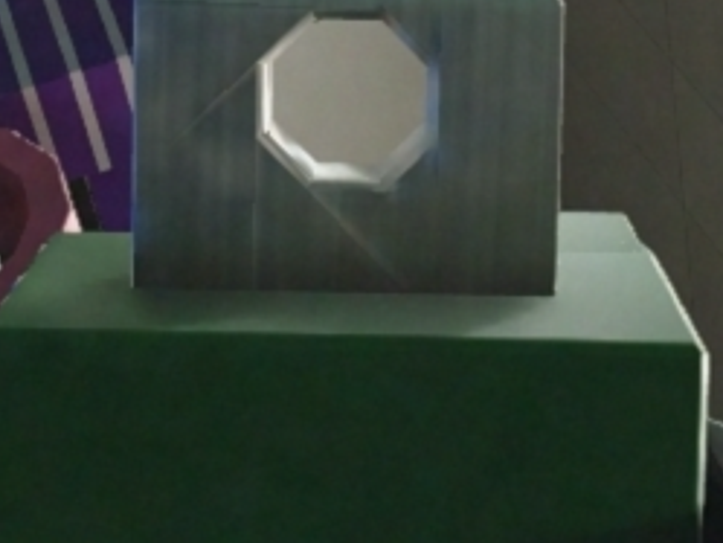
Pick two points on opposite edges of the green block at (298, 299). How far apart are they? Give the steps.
True span ≈ 4.7 cm
Endpoints: (5, 299), (676, 299)
Span in the image = 676 - 5 = 671 px
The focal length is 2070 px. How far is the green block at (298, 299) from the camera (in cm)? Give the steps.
Depth = focal length × true span / span in the image = 2070 × 4.7 / 671 = 14.5 cm
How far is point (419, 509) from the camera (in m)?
0.135
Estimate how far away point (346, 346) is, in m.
0.134
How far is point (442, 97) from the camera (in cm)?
14.4
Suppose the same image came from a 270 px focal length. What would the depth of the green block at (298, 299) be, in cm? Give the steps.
Depth = focal length × true span / span in the image = 270 × 4.7 / 671 = 1.9 cm
